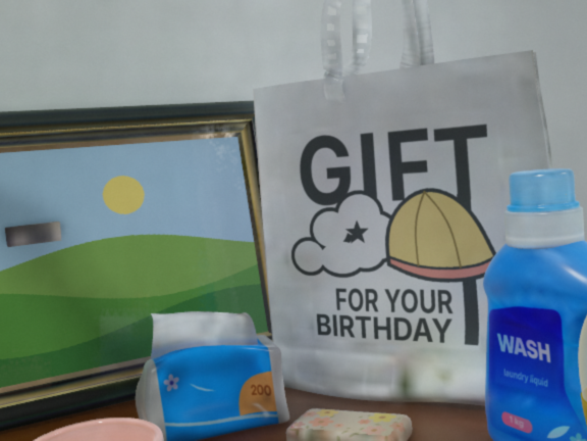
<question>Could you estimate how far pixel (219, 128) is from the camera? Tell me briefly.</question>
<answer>The depth of pixel (219, 128) is 947 mm.</answer>
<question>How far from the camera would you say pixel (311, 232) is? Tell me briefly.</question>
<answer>Pixel (311, 232) has a depth from the camera of 803 mm.</answer>
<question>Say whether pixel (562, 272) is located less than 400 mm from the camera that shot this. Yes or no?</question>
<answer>No.</answer>
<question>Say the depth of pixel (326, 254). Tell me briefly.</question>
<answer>Along the camera's viewing axis, pixel (326, 254) is 797 mm out.</answer>
